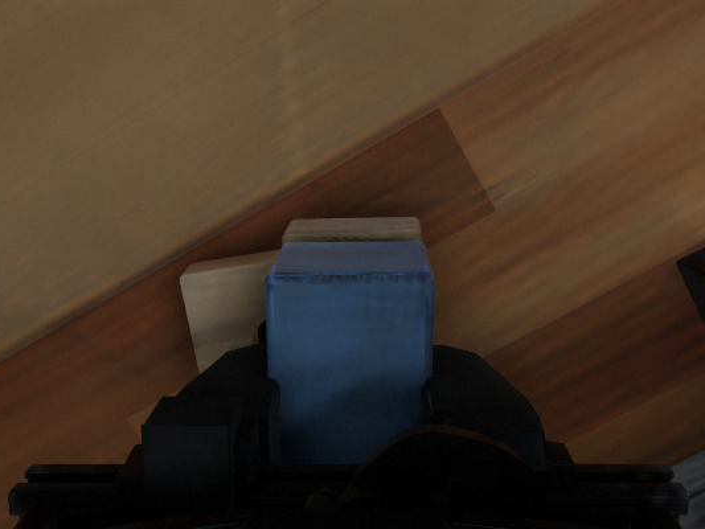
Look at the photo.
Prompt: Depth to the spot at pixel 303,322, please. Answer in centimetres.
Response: 15 cm.

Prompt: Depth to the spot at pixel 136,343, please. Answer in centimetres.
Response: 22 cm.

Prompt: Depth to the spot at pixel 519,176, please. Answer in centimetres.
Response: 21 cm.

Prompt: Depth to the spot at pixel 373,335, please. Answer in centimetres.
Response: 15 cm.

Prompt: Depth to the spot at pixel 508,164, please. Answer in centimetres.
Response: 21 cm.

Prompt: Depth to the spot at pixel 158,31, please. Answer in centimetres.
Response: 20 cm.

